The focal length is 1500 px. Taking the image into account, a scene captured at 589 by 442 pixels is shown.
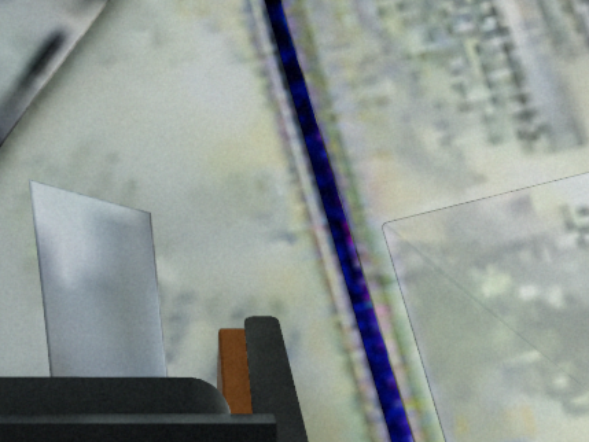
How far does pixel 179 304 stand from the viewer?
0.197m

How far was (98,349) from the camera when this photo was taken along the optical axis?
0.192 m

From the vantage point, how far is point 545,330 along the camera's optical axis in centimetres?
20.0

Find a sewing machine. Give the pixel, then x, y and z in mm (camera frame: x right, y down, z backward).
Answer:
[438,17], at (20, -28, -208)

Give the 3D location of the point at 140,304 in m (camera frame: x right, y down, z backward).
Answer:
(-0.020, 0.011, -0.193)

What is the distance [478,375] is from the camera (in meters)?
0.198

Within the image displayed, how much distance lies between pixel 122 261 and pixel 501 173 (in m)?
0.052

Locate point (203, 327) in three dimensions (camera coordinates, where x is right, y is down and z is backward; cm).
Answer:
(-1.2, 1.4, -19.7)

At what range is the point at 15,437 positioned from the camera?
8.0cm

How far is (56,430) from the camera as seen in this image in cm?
8.1

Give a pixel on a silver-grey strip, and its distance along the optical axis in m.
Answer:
(122,312), 0.193 m

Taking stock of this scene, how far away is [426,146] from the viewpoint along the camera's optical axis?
20.4cm

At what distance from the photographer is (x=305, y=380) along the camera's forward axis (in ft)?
0.645
